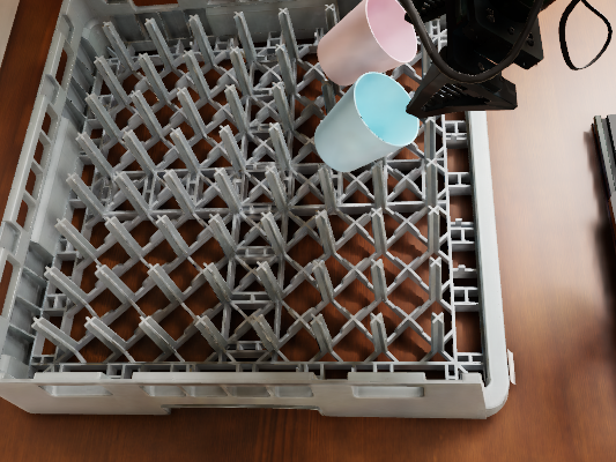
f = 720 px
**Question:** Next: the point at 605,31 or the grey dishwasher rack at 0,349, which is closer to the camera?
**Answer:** the grey dishwasher rack at 0,349

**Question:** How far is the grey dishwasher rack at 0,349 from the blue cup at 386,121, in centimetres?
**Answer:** 43.8 centimeters

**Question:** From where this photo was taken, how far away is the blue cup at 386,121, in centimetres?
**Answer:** 70.8 centimeters

